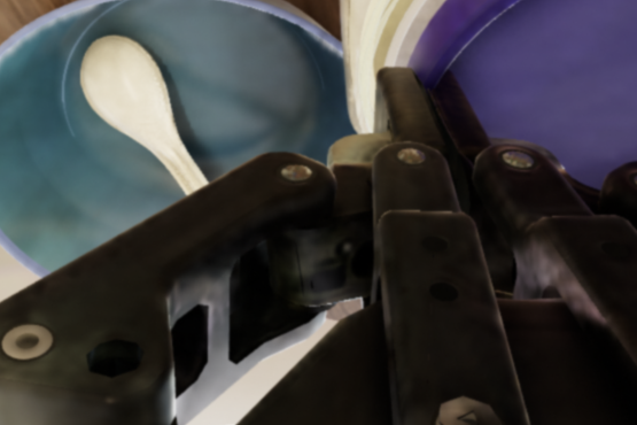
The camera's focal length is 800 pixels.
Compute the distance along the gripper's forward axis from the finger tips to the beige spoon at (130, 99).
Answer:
15.7 centimetres
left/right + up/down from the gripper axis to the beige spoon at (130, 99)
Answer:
8.7 centimetres to the left, then 6.6 centimetres down
